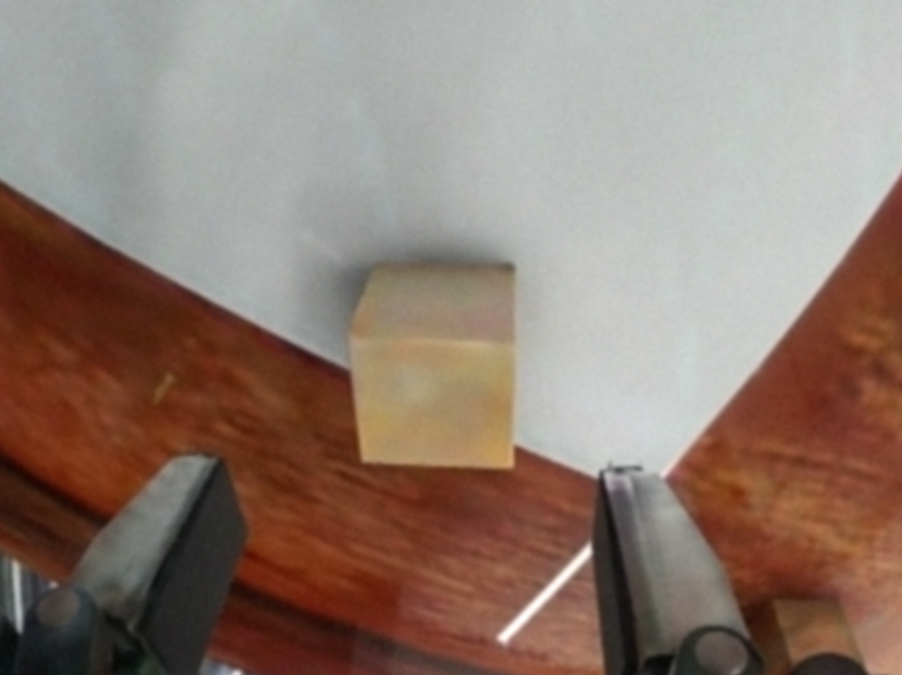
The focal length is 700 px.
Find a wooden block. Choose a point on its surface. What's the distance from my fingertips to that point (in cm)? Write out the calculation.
Where the fingertips would meet: at (415, 473), depth: about 11.1 cm
Wooden block: at (440, 383), depth: about 12.2 cm
Ahead = object depth - fingertip depth = 12.2 - 11.1 = 1.1 cm
Right of the fingertips: about 0.3 cm
Down from the fingertips: about -1.3 cm
Straight-line distance = sqrt(ahead^2 + right^2 + down^2) = sqrt(1.1^2 + 0.3^2 + (-1.3)^2) = 1.7 cm
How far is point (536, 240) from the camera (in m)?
0.144
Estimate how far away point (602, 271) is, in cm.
14.7
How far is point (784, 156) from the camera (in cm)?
13.6
